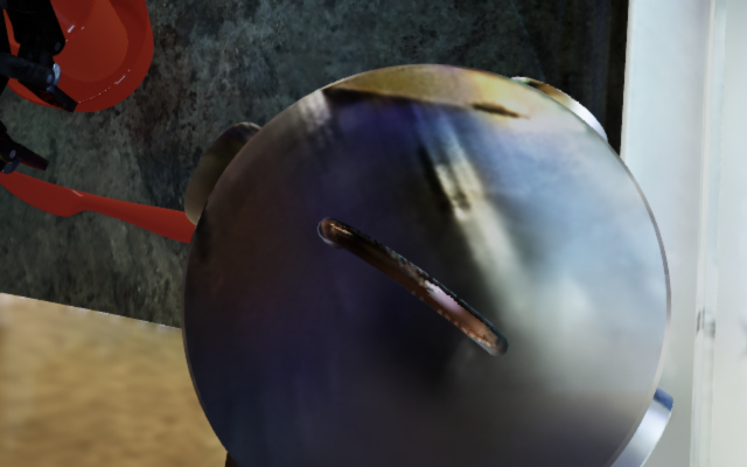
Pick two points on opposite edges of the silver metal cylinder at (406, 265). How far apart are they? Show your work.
Physical size ~ 16.1 cm
Opposite edges: (184, 265), (667, 265)
Size in pixels = 667 - 184 = 483 px
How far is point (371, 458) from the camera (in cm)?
29.2
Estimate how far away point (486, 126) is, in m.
0.311
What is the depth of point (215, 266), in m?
0.314
